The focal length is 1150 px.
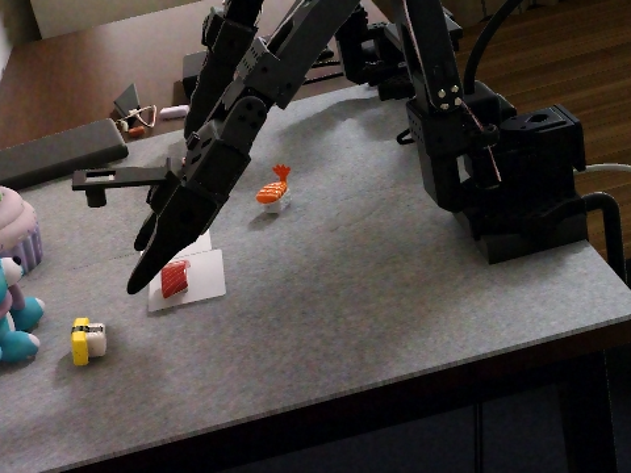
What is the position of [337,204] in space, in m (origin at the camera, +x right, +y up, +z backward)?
(0.019, 0.029, -1.020)

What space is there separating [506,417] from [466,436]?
79 mm

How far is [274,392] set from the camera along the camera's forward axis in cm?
76.9

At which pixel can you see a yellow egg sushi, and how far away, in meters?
(92, 334), 0.854 meters

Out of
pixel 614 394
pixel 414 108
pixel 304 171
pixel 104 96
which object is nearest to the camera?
pixel 414 108

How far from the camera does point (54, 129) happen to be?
1.400 m

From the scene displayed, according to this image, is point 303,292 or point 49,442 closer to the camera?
point 49,442

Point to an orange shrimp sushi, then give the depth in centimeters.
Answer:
(275, 204), 102.2 centimeters

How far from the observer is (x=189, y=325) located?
0.876 meters

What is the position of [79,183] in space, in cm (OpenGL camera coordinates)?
(-16.8, 3.8, -81.7)

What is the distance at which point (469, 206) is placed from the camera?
34.79 inches

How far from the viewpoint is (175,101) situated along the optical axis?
1.400 meters

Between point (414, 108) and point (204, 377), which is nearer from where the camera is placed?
point (204, 377)

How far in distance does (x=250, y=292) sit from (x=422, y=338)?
171 mm

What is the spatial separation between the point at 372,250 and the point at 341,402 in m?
0.187

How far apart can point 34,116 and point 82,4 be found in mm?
491

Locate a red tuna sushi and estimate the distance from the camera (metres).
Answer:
[176,270], 0.915 metres

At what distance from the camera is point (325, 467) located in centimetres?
186.7

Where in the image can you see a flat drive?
(24, 170)

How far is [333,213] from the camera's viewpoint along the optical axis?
3.296ft

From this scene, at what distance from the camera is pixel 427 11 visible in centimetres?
79.3
